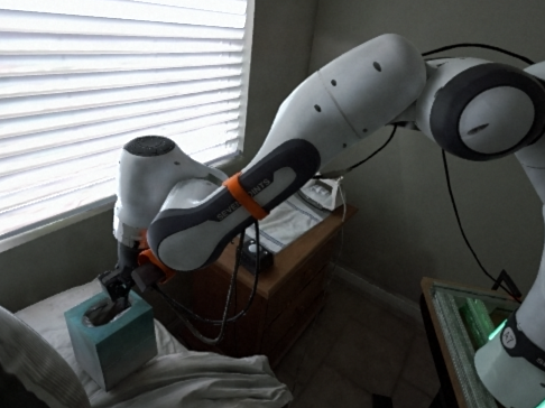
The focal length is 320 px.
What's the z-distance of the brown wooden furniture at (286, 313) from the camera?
4.3 ft

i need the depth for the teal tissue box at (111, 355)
2.0 ft

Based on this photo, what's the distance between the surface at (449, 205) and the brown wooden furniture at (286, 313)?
2.7 ft

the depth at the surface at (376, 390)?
4.5 ft

